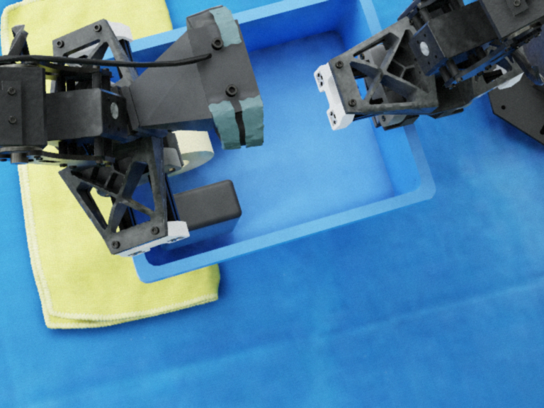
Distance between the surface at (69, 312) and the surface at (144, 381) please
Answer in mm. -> approx 85 mm
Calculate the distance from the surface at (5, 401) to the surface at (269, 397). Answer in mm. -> Roughly 217 mm in a straight line.
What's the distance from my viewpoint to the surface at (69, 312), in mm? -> That's 1015 mm.
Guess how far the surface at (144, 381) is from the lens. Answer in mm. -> It's 1021 mm away.
